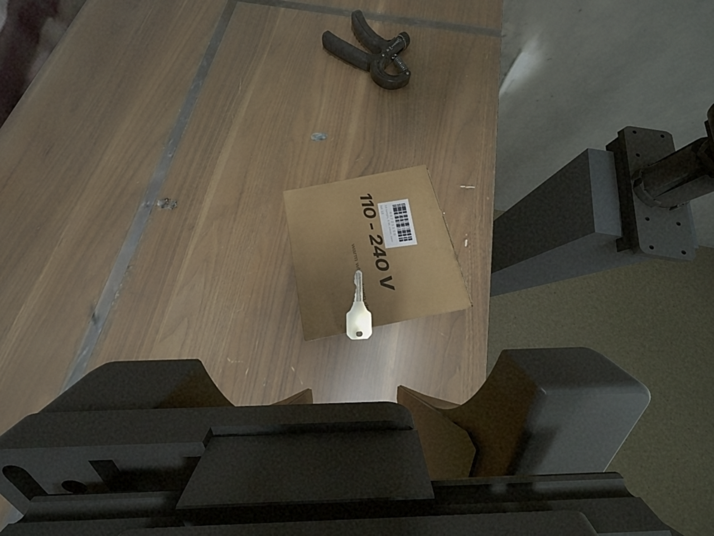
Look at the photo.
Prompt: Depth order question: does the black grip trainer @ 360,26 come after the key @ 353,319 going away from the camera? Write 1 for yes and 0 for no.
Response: 1

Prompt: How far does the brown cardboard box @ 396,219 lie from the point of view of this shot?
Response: approx. 23.2 centimeters

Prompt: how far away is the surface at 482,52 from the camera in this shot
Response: approx. 40.7 centimeters

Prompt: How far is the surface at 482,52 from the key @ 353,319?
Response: approx. 50.7 centimeters

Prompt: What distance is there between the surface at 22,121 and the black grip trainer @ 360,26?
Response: approx. 54.1 centimeters

